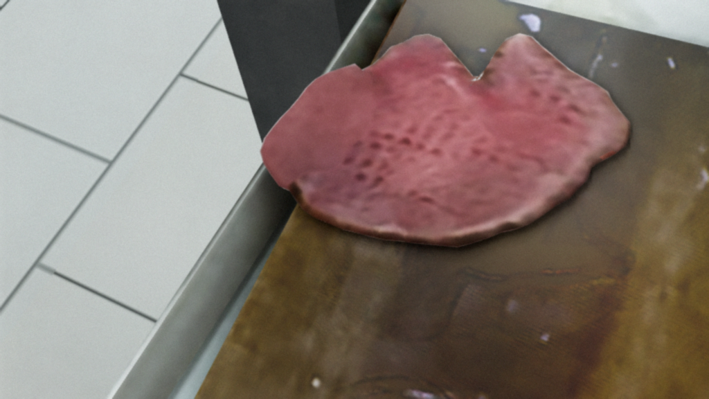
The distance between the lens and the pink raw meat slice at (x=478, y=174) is 17.4 in.
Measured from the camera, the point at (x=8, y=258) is 60.1 in away.
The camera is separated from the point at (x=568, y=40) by 19.2 in.
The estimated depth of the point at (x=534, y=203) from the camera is 17.0 in.
